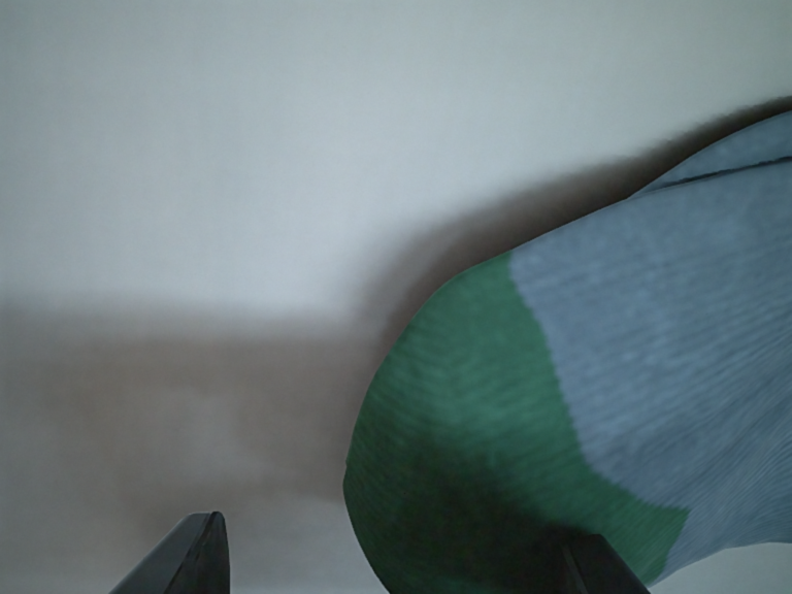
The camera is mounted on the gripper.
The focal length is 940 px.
left shift needed to align gripper with the spot at pixel (268, 510)? Return a boolean.
True
In the gripper's frame of reference, is the spot at pixel (687, 144) up or down from the jaws' axis, and how much? Spell it out.
Five centimetres up
What's the forward offset of the spot at pixel (268, 510) from the fingertips along the tool axis? Spell it out.
Three centimetres
